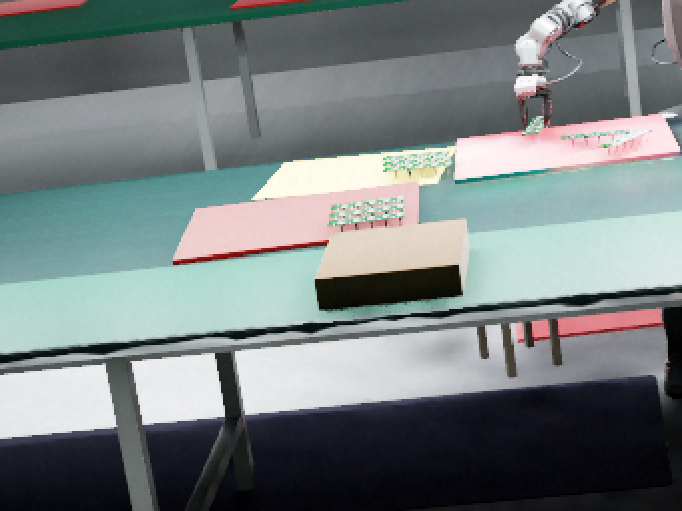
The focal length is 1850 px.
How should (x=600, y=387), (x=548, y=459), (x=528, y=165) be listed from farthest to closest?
(x=600, y=387) > (x=548, y=459) > (x=528, y=165)

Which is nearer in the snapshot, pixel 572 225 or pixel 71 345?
pixel 71 345

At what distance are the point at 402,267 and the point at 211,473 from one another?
3.182 ft

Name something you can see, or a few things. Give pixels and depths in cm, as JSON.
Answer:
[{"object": "carton", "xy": [337, 275], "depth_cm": 327.6}]

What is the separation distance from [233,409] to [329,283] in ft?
3.757

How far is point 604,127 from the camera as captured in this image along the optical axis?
169.50 inches

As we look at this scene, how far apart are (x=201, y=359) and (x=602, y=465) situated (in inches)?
61.20

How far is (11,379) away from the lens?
5.484m

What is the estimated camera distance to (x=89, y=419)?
16.580 feet

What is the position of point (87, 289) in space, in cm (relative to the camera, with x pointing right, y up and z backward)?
(-49.5, -6.7, -364.0)

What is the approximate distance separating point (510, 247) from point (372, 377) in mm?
1603

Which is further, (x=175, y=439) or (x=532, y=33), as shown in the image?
(x=175, y=439)

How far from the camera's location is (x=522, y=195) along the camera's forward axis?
3.861m

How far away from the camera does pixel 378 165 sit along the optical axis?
4.296 meters

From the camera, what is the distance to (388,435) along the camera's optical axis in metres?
4.611

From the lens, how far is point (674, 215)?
3555mm

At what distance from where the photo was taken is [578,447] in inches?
171.69

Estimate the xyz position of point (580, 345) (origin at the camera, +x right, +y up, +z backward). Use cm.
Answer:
(65.7, -24.7, -505.7)
